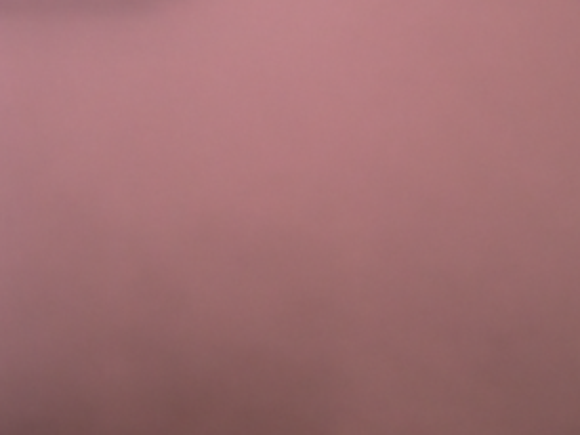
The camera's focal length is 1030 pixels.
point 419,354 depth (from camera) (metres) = 0.088
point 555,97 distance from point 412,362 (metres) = 0.025
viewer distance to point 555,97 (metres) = 0.083
